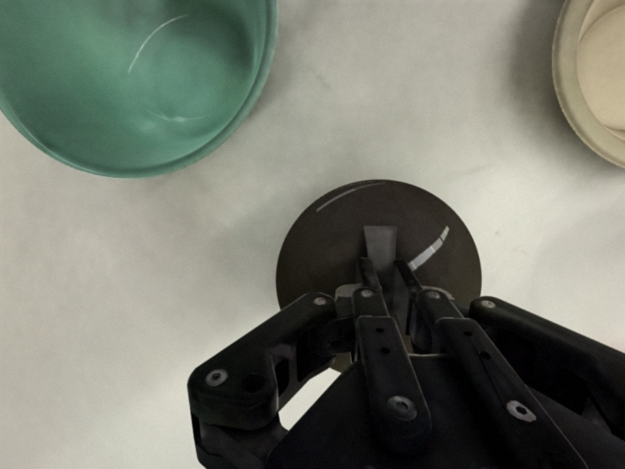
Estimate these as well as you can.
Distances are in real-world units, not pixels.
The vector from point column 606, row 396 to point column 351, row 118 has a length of 0.219 metres.
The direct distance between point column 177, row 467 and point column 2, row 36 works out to 0.350 metres.
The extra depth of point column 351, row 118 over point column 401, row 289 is 0.108 metres.
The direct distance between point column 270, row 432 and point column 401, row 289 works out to 0.085 metres.
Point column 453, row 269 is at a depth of 0.170 metres.
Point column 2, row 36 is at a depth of 0.182 metres.
